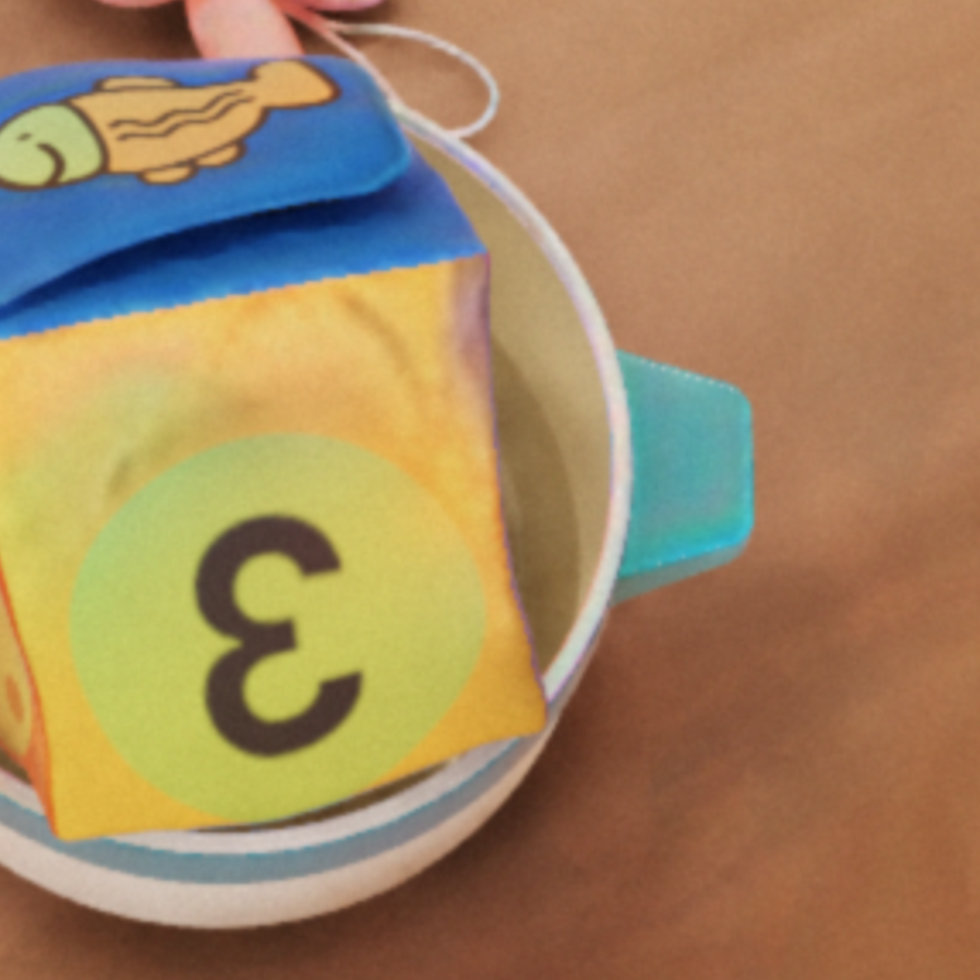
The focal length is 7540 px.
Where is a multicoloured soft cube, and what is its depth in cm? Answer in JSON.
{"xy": [330, 560], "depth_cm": 107.3}
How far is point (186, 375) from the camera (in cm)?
106.0
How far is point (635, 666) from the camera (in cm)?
116.9
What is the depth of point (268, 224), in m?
1.07
